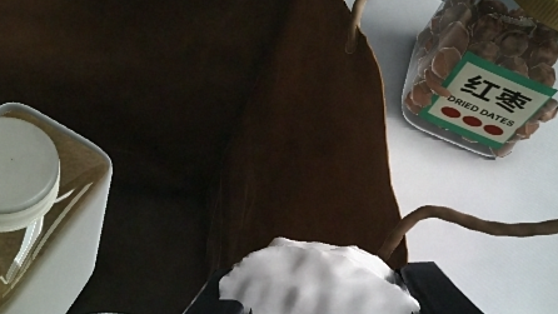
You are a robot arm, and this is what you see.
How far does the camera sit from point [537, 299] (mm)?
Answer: 511 millimeters or so.
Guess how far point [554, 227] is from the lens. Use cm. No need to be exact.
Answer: Approximately 17 centimeters.
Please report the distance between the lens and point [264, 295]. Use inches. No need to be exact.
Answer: 4 inches from the camera.
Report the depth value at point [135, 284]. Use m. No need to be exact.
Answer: Roughly 0.45 meters.
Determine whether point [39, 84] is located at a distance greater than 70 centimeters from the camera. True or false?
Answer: False.
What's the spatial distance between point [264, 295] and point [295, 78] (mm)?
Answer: approx 197 millimeters
